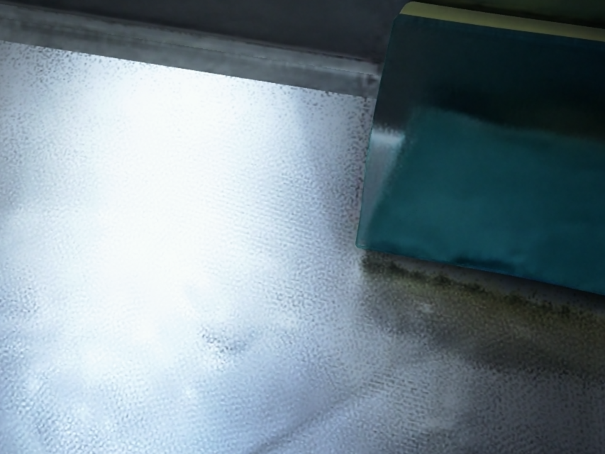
point (325, 61) depth (centimetres) = 33.9
point (357, 157) depth (centimetres) = 33.2
point (402, 232) depth (centimetres) = 30.7
point (540, 158) depth (centimetres) = 29.2
point (241, 249) depth (centimetres) = 32.4
